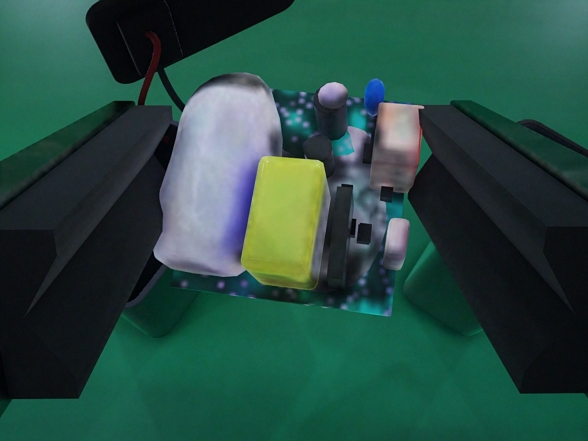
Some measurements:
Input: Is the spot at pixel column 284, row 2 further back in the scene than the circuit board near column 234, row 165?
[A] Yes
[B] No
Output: A
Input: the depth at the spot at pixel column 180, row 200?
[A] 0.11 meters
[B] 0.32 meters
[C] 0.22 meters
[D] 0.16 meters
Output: A
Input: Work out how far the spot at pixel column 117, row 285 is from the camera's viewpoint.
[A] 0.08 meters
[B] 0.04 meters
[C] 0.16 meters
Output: A
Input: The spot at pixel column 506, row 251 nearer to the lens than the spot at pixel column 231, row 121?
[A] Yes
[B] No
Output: A
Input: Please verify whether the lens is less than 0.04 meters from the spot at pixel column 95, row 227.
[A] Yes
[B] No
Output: B
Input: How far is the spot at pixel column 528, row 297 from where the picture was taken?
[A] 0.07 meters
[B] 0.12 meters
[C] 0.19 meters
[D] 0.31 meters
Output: A
